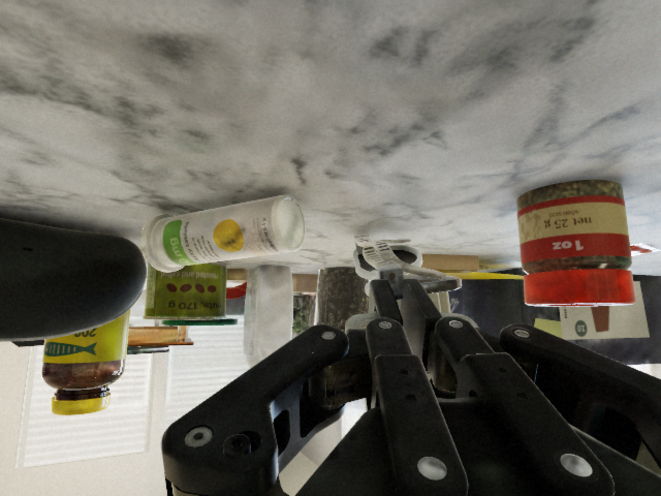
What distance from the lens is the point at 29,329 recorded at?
8.38 inches

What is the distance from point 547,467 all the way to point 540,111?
0.312 ft

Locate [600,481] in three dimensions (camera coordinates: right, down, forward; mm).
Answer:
(45, 39, 66)

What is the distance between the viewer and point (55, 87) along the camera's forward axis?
106 mm

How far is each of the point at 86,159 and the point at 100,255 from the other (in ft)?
0.37

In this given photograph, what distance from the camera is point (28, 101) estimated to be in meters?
0.11

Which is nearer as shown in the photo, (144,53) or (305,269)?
(144,53)

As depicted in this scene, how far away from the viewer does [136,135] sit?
13.4 centimetres

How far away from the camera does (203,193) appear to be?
0.20m

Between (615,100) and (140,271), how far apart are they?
27.2cm

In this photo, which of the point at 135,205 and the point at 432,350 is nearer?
the point at 432,350

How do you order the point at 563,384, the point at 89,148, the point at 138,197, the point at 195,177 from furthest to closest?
1. the point at 138,197
2. the point at 195,177
3. the point at 89,148
4. the point at 563,384

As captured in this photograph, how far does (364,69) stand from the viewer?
9.8 centimetres

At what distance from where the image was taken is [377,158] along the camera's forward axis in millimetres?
152

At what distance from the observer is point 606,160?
15.4 cm

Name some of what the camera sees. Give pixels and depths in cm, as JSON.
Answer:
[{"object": "red capped small jar", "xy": [562, 241], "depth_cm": 17.2}, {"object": "white framed glasses", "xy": [394, 270], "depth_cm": 16.5}, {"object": "yellow packet", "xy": [510, 265], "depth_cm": 44.3}]

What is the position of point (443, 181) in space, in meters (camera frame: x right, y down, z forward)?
(0.051, -0.030, 0.177)

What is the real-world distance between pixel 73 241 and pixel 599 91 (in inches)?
10.52
